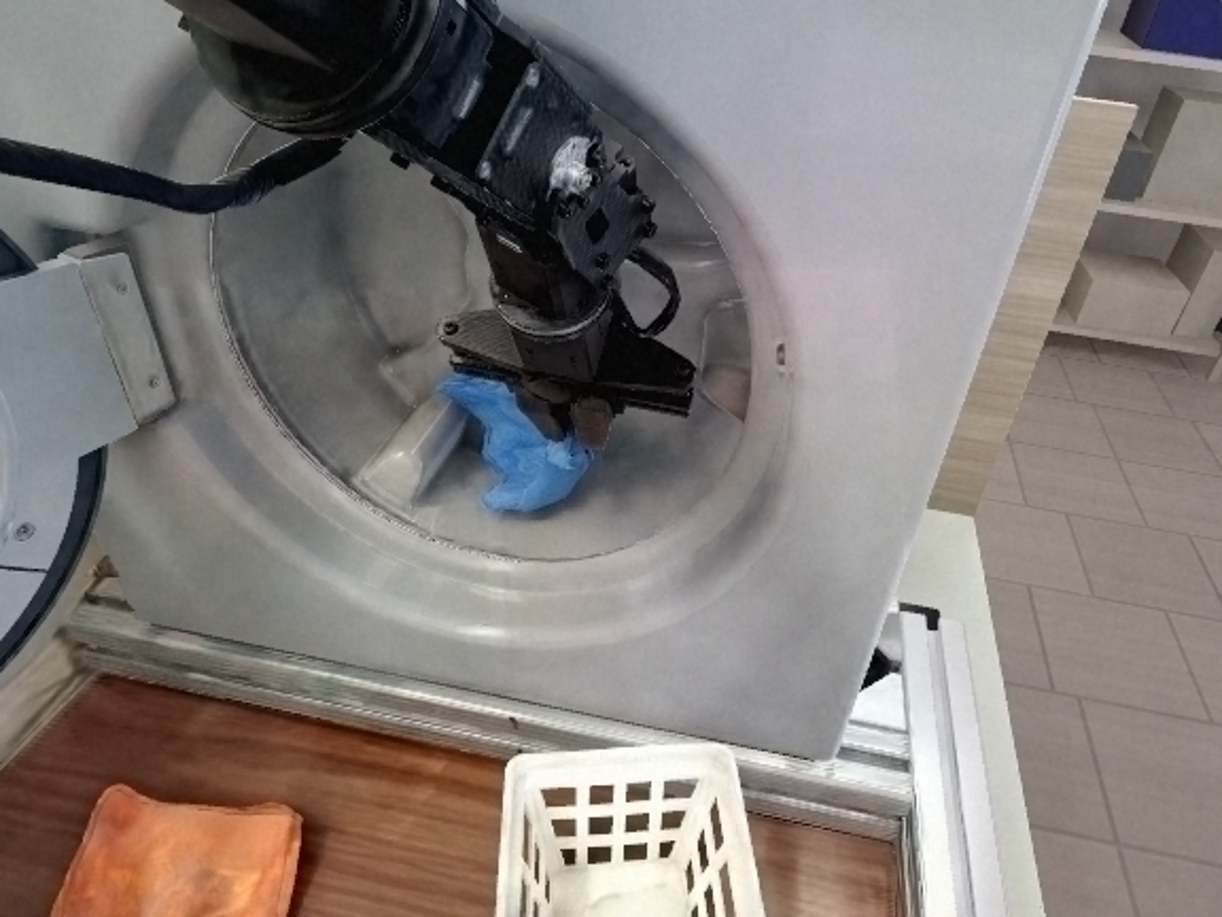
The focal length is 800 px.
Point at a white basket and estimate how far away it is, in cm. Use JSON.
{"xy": [635, 884], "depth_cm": 37.2}
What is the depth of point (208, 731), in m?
0.417
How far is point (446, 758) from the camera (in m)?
0.417
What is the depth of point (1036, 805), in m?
1.390
